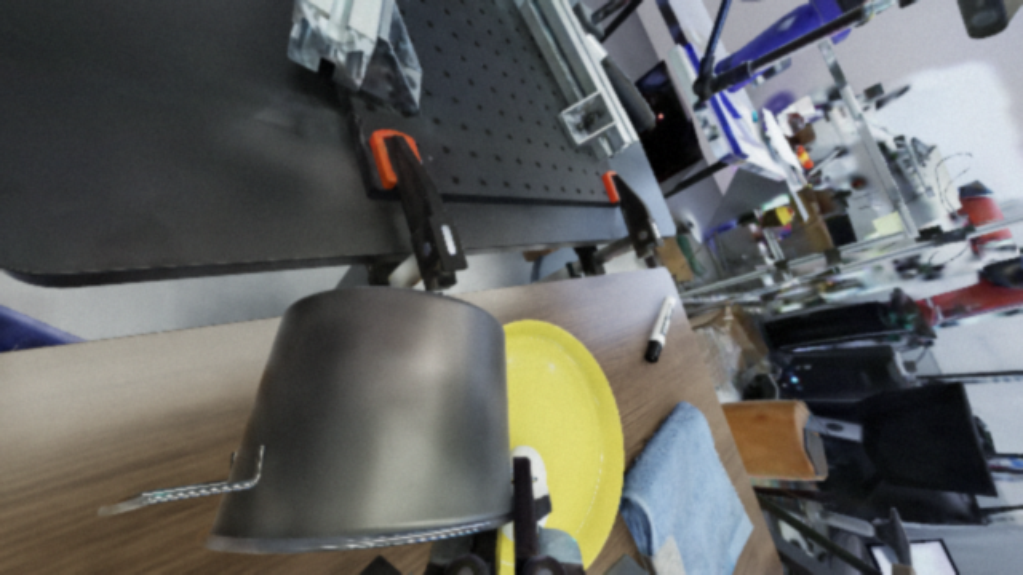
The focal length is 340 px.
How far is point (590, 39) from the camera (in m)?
0.479
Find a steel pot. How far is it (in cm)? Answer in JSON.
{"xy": [358, 443], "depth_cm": 8.6}
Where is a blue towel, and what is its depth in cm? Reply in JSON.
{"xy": [697, 513], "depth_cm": 33.9}
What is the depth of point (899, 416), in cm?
124.6
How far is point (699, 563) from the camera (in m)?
0.317
